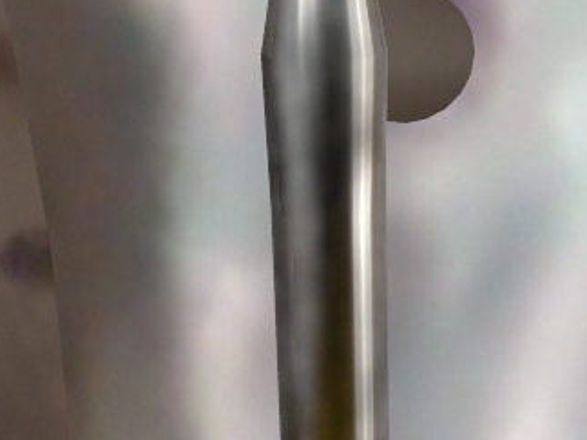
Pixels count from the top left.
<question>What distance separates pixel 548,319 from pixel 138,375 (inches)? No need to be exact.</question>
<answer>1 inch</answer>
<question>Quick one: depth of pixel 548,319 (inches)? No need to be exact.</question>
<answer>3 inches</answer>
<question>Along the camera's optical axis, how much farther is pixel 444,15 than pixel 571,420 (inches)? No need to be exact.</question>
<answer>4 inches</answer>
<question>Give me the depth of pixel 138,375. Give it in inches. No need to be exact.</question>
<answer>3 inches</answer>
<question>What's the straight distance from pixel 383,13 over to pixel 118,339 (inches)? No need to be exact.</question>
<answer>5 inches</answer>
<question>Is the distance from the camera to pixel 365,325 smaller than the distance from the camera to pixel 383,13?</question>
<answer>yes</answer>
